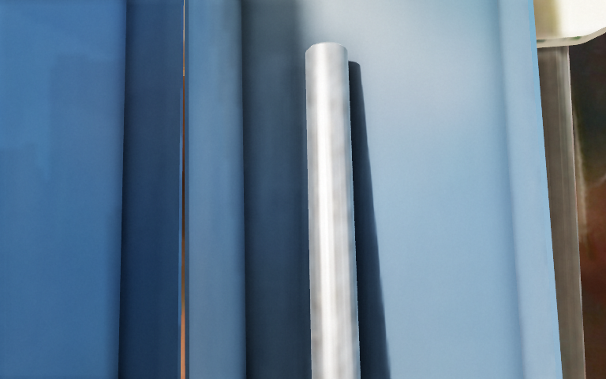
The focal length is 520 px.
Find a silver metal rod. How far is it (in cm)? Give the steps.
Location: (341, 329)
Endpoints: (308, 211), (354, 209)
Size in the image = sqrt((354 - 308)**2 + (211 - 209)**2) = 46 px
Actual size ~ 1.3 cm
Depth = focal length * actual size / size in the image = 520 * 1.3 / 46 = 14.7 cm
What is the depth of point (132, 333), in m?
0.135
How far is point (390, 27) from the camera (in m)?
0.169
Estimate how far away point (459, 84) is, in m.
0.162
